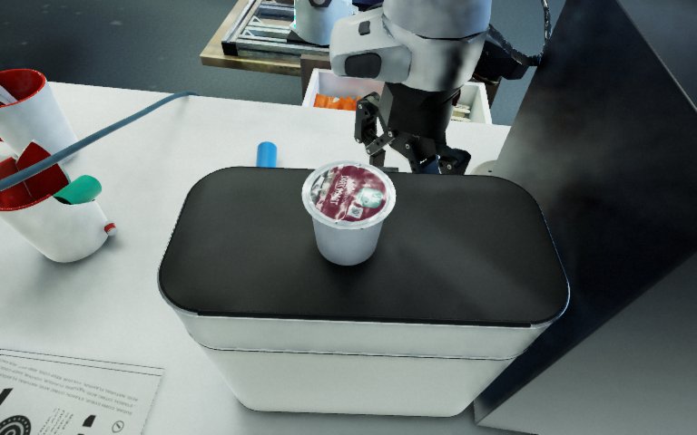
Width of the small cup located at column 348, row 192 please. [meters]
0.047
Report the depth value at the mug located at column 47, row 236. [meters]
0.428
